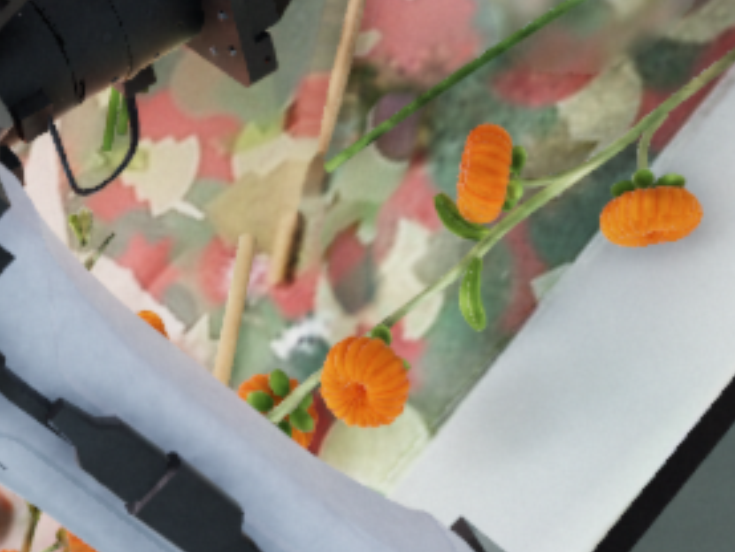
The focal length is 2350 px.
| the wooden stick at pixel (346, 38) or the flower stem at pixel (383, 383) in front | flower stem |
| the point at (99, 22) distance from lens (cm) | 84 |
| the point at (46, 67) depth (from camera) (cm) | 83 |
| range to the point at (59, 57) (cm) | 84 |
